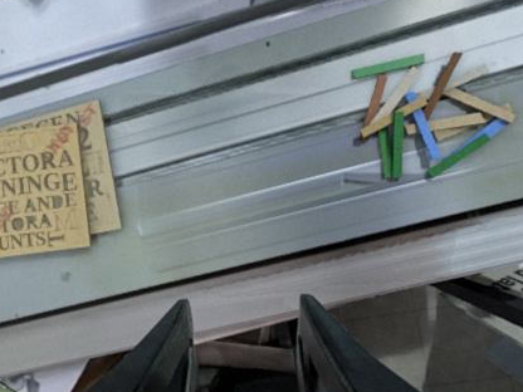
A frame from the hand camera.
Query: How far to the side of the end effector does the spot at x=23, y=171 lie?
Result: Left 28.5 centimetres
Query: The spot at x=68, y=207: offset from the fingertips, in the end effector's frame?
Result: Left 22.2 centimetres, down 9.5 centimetres and forward 27.1 centimetres
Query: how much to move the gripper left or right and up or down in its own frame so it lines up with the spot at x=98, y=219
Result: Left 18.5 centimetres and down 11.0 centimetres
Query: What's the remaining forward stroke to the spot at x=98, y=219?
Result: 26.7 centimetres
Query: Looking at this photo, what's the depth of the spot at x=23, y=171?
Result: 38.4 centimetres
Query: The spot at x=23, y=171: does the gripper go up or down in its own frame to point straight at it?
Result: Down
